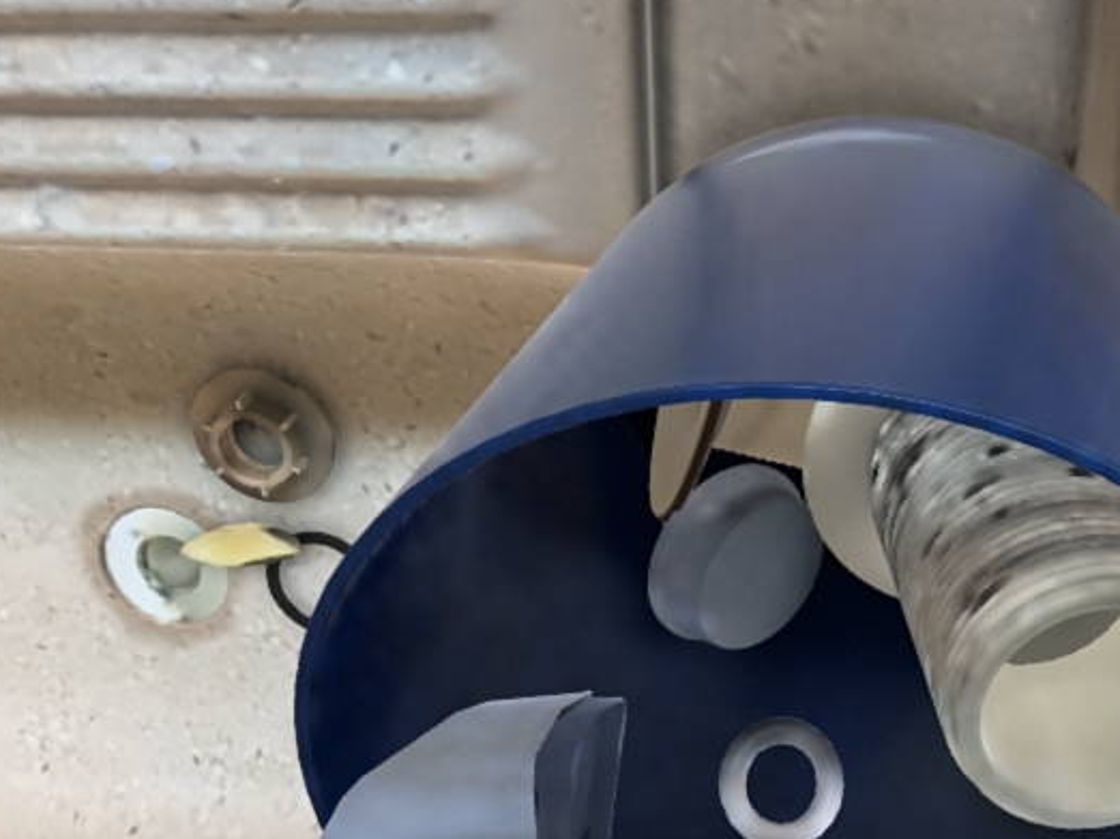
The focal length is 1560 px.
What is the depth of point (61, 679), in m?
0.707
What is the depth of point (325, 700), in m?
0.174
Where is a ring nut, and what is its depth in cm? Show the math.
Position in the image: (305, 445)
Edges: (208, 380), (317, 488)
Span in pixels = √((317 − 208)² + (488 − 380)²) = 153 px
Actual span ≈ 6.0 cm
Depth = focal length × actual span / span in pixels = 1560 × 6.0 / 153 = 61.2 cm
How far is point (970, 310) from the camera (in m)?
0.168
